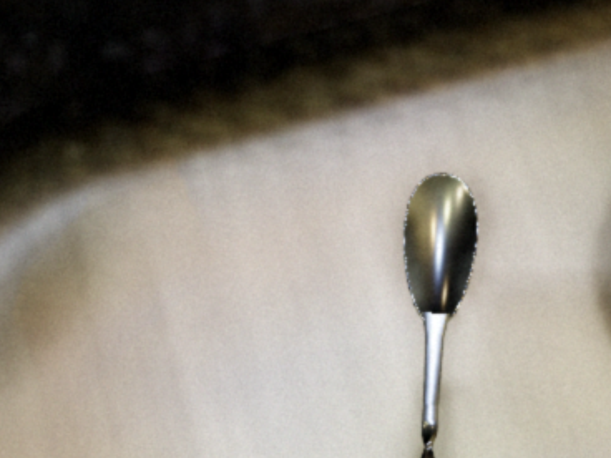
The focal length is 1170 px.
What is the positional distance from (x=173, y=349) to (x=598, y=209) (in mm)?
118

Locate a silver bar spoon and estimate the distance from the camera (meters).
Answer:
(427, 266), 0.304 meters

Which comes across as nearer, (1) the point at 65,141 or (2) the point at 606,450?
(2) the point at 606,450

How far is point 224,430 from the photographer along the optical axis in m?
0.30

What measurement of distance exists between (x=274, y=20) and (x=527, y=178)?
0.08 metres

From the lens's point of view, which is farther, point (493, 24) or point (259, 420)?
point (493, 24)

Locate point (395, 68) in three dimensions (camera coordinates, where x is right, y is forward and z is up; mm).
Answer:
(25, 318, 44)

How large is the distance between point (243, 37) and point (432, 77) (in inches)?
2.21

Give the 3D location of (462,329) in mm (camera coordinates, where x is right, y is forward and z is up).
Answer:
(41, 301, -26)

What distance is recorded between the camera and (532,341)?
30.0cm

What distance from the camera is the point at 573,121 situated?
0.32m

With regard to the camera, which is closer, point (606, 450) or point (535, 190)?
point (606, 450)

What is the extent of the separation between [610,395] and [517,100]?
0.08 meters

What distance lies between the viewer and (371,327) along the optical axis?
0.30m

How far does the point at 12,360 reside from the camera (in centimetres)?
30.3

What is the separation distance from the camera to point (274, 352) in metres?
0.30

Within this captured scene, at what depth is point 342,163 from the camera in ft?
1.04

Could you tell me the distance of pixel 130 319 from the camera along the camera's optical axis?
305mm
